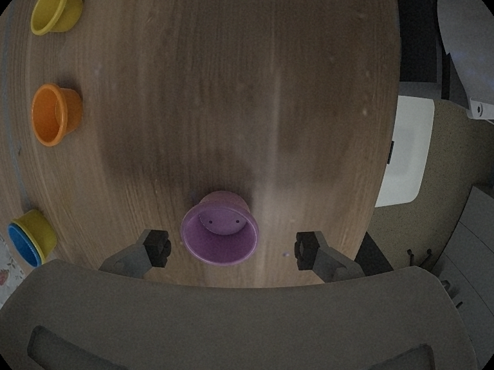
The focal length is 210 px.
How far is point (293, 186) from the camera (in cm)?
17.0
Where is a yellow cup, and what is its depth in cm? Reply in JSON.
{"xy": [42, 229], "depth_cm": 17.8}
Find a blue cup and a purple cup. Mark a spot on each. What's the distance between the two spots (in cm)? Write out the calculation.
Blue cup: pixel (28, 252), depth ≈ 17.5 cm
Purple cup: pixel (203, 227), depth ≈ 18.1 cm
Offset across the image ≈ 30.3 cm
Depth offset = 18.1 - 17.5 = 0.6 cm
Distance = sqrt(offset across the image^2 + depth offset^2) = sqrt(30.3^2 + 0.6^2) = 30.3 cm
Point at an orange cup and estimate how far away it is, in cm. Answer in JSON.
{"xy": [49, 109], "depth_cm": 12.6}
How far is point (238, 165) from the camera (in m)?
0.16
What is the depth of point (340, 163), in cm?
16.1
